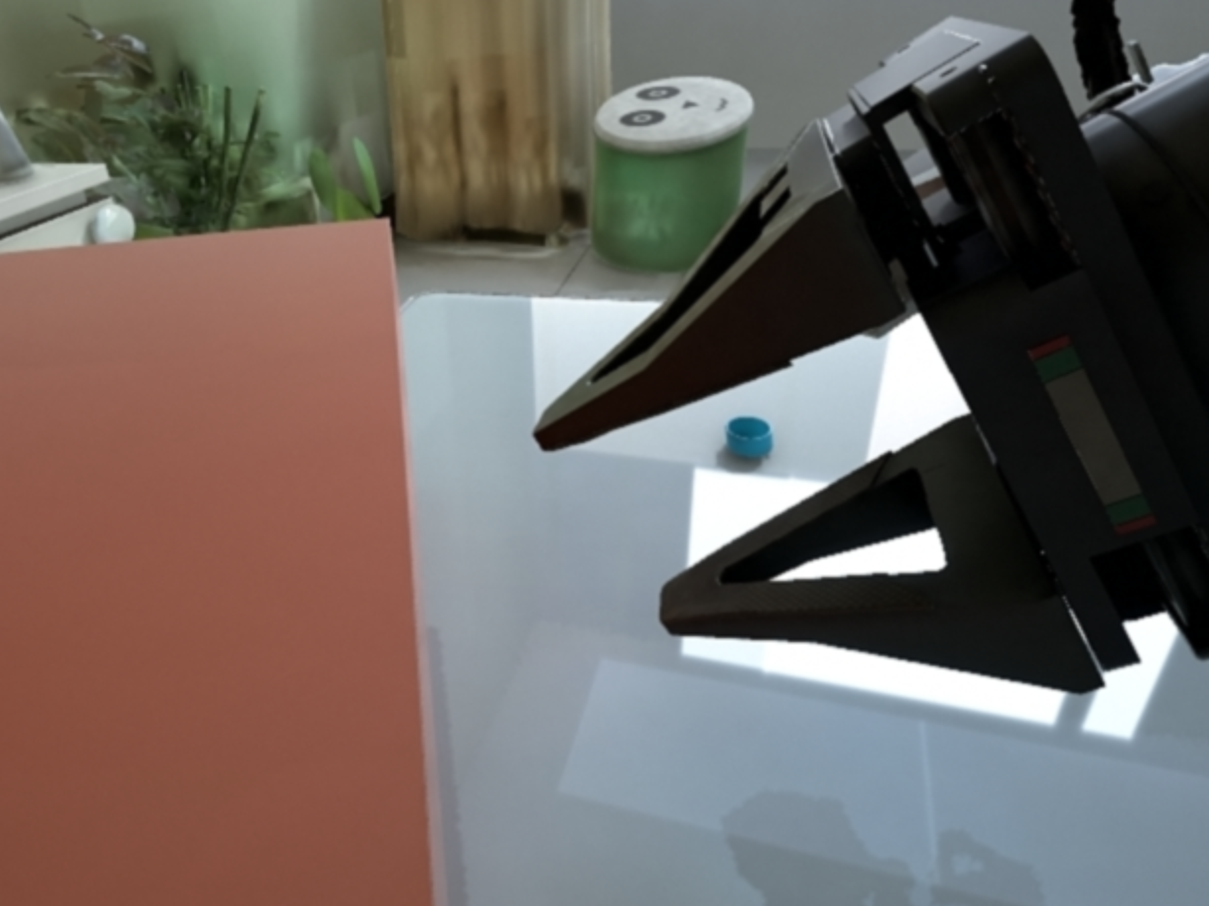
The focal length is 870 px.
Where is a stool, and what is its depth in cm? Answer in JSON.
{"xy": [658, 142], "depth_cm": 169.8}
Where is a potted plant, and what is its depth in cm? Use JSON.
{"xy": [111, 142], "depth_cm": 109.0}
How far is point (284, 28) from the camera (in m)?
1.683
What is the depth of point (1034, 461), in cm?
12.6
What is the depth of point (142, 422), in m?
0.188
